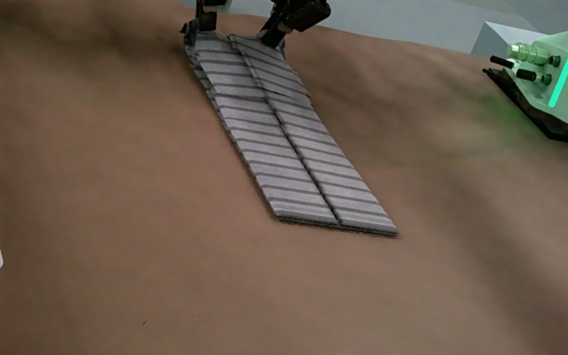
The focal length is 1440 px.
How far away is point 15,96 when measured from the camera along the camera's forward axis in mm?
1561

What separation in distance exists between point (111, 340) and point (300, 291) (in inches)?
9.80

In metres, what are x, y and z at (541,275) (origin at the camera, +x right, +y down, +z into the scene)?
(0.292, 0.111, 1.634)

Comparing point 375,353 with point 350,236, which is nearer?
point 375,353

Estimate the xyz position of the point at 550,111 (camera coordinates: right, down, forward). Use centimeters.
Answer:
(38.0, -9.4, 205.9)

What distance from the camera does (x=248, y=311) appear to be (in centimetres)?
134.0

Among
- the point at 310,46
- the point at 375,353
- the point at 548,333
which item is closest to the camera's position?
the point at 375,353

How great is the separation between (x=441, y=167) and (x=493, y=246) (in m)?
0.18

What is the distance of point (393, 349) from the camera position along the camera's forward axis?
54.08 inches

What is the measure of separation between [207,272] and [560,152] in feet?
2.58

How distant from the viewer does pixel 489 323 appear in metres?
1.49

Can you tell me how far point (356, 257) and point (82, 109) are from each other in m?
0.35

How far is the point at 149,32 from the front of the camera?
186.0 centimetres

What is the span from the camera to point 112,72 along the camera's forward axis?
1705mm

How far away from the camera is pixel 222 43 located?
1830 mm

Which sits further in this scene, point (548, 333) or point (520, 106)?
point (520, 106)

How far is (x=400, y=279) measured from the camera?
59.19 inches

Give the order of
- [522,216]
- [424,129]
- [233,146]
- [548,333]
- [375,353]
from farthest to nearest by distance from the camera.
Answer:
[424,129]
[522,216]
[233,146]
[548,333]
[375,353]

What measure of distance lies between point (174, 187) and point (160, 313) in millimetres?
247

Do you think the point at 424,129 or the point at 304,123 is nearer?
the point at 304,123

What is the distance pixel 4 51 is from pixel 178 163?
26.1cm

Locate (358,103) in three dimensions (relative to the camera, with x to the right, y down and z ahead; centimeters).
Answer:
(9.8, -9.8, 190.0)

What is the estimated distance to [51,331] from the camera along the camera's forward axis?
120.1cm
